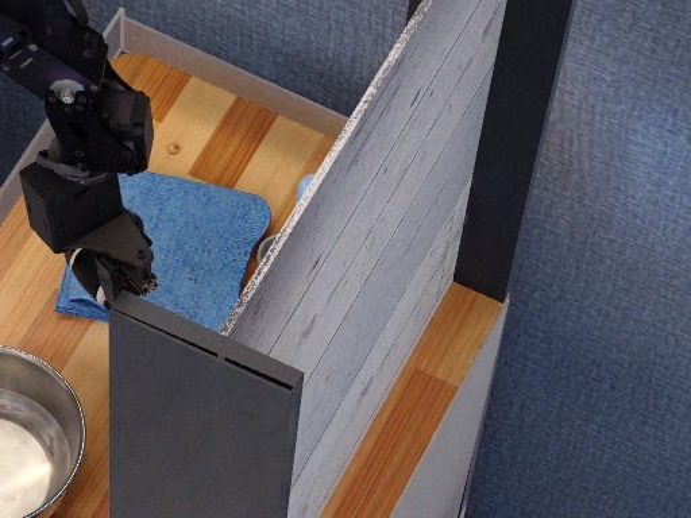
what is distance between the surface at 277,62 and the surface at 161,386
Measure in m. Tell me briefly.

Straight line: 0.65 metres.

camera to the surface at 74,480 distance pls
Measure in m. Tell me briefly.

Estimated at 1.57 metres.

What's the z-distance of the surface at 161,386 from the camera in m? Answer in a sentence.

It's 1.17 metres away.

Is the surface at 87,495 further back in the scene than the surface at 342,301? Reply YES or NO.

YES.

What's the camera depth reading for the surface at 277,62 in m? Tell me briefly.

Approximately 1.79 metres.

